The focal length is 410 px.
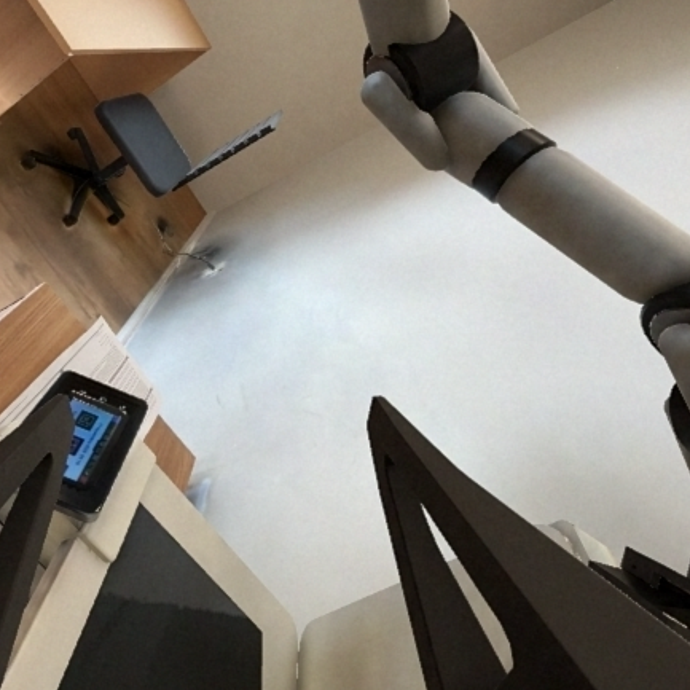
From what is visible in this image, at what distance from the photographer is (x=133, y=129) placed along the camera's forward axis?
4.377 feet

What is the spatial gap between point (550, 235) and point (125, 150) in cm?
154.3

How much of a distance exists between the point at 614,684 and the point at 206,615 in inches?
15.55

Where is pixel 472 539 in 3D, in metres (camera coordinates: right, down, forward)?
(0.018, 0.030, 0.091)

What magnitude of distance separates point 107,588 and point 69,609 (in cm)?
3.0

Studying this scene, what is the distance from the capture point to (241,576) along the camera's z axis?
448 millimetres

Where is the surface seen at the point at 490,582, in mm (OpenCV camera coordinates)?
(19, 34, 88)

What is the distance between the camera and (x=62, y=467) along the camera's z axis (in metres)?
0.111

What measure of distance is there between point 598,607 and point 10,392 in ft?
2.080

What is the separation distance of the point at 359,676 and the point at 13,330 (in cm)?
55.4

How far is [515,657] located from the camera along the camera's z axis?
0.278 ft

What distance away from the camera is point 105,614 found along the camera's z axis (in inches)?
11.60

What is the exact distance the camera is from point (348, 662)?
18.21 inches

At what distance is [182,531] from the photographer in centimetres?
38.3

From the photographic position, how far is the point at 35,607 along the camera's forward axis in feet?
0.832

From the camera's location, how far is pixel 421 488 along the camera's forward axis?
0.107 metres

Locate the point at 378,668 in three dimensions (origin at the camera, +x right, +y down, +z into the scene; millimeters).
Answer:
(6, 246, 438)
